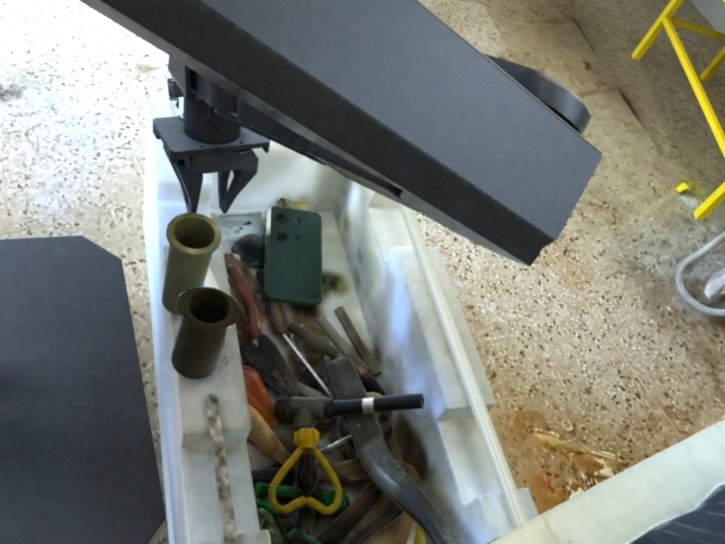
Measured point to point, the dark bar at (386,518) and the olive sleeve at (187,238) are 387 millimeters apart.
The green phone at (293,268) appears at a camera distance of 986 millimeters.
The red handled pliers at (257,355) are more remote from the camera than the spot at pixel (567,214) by 459 millimeters.
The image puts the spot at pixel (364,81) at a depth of 352 millimeters.
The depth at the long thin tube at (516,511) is 725 millimeters.
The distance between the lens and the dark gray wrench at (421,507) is 754 millimeters.
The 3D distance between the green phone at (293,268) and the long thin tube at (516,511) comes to 449 millimeters.
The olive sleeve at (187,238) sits 708 millimeters from the camera.
